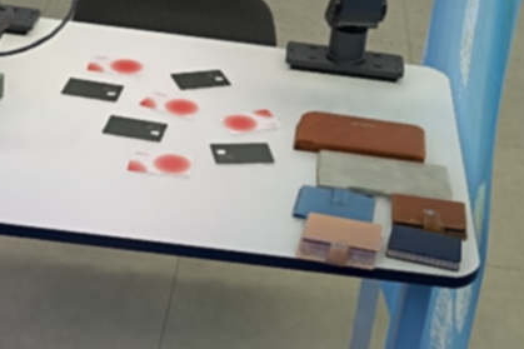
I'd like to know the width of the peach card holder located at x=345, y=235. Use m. 0.10 metres
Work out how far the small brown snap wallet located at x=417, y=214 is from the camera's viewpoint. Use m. 1.53 metres
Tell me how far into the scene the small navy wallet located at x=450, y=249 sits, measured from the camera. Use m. 1.47 metres
